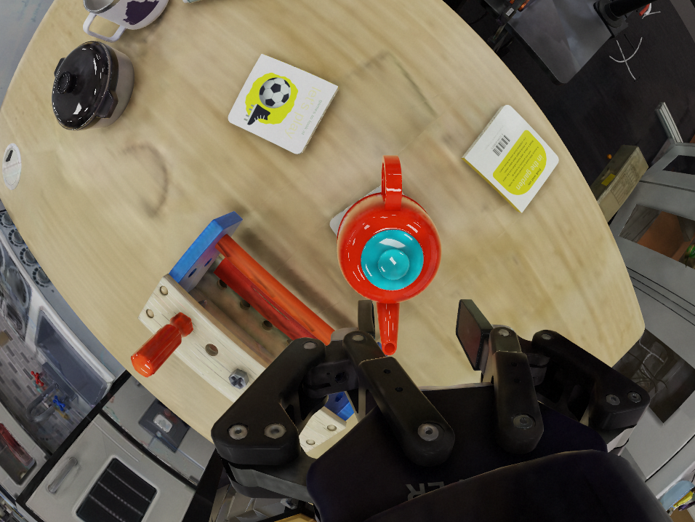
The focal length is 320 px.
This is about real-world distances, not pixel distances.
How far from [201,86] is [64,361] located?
81.6cm

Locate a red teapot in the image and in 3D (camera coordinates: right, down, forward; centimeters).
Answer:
[406, 213], at (5.2, -4.2, 27.6)

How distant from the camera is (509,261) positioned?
14.87 inches

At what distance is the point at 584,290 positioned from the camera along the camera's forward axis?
0.384 meters

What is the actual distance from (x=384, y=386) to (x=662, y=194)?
5.229 ft

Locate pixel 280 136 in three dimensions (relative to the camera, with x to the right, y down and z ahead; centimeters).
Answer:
(-7.4, -13.9, 33.4)

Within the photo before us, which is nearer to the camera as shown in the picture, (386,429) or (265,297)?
(386,429)

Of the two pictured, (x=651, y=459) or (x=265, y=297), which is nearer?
(x=265, y=297)

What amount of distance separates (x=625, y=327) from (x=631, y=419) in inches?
20.56

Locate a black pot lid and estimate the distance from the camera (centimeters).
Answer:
(83, 63), 24.9 centimeters

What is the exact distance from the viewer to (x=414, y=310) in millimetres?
403

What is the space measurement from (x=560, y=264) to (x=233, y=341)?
0.421 meters

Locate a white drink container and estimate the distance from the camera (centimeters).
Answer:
(110,4), 21.1 centimeters

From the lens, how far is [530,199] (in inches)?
13.41

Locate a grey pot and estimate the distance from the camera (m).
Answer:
[125, 67], 0.296 m

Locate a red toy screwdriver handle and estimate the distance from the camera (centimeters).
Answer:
(163, 338), 24.1 centimeters

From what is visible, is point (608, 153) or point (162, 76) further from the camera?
point (608, 153)

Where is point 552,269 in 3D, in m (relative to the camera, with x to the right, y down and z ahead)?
(0.282, 0.011, 0.378)

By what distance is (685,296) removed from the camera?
0.637 metres

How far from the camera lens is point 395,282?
285mm

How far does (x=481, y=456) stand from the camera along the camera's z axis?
6.4 centimetres

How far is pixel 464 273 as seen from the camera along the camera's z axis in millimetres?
385

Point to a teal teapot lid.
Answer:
(399, 248)
